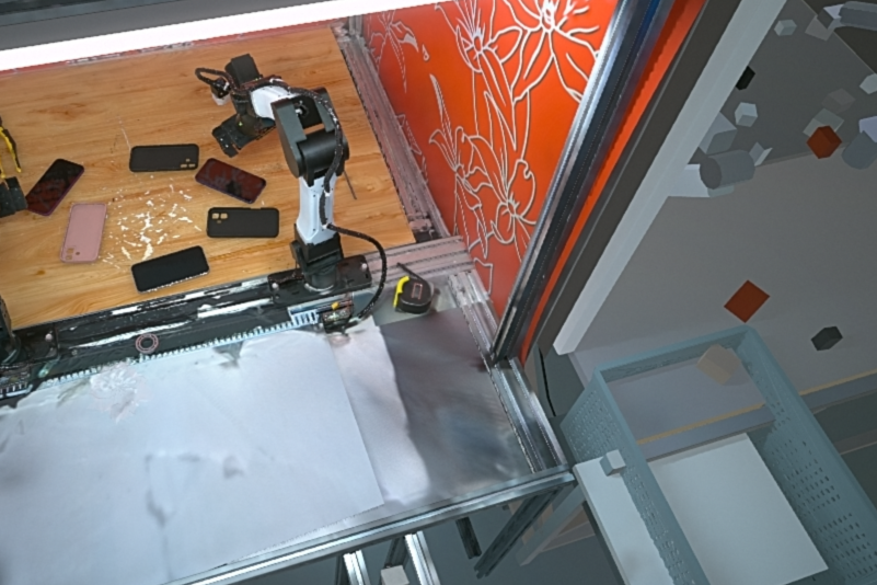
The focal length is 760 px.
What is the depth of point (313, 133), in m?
1.201
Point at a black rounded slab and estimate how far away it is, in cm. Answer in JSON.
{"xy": [258, 218], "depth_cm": 160.5}
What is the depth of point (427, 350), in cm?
144.6
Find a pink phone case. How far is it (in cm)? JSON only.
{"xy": [81, 239], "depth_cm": 155.2}
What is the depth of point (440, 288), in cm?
152.8
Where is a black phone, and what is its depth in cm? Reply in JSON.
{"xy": [221, 181], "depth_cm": 165.1}
